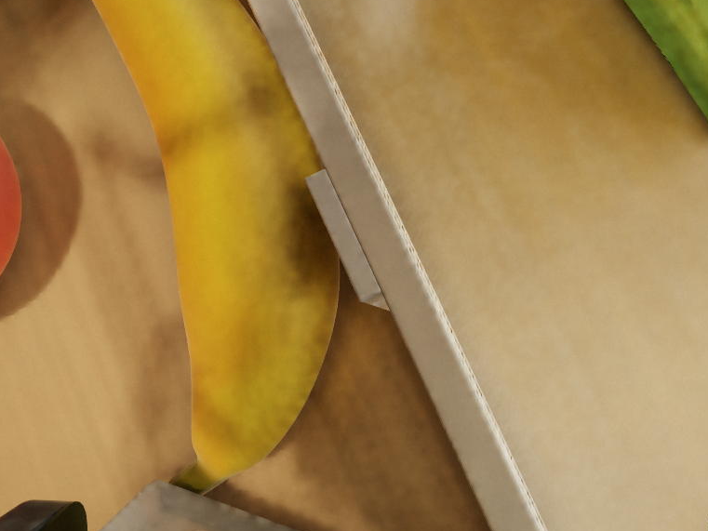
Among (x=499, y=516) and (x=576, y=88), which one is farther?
(x=576, y=88)

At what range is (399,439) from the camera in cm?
17.5

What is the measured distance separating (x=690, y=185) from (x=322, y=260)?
0.106 metres

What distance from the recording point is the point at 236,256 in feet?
0.477

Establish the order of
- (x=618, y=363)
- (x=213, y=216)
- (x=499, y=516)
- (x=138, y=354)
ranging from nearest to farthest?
(x=499, y=516) → (x=213, y=216) → (x=618, y=363) → (x=138, y=354)

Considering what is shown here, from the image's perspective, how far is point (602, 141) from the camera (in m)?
0.180

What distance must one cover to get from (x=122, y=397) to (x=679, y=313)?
165 mm

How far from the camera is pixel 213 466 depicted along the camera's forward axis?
0.163 metres

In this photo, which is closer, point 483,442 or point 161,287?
point 483,442

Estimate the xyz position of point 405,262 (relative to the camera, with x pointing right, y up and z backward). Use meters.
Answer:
(0.011, 0.000, -0.131)

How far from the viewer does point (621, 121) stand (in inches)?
7.06

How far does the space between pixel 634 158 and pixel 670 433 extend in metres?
0.078

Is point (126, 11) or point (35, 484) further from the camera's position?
point (35, 484)

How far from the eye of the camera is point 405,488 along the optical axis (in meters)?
0.173

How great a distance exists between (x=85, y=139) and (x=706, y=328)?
0.195 m

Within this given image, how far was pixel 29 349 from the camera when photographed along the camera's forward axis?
201 mm

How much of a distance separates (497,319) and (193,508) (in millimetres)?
100

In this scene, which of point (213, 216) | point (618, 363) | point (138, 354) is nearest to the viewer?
point (213, 216)

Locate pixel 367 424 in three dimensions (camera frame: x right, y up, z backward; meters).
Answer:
(0.004, -0.046, -0.177)

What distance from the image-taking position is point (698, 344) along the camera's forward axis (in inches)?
6.62

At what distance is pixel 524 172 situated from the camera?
0.183 metres

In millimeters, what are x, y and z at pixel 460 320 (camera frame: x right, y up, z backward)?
(31, -16, -181)

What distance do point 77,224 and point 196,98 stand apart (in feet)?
0.246
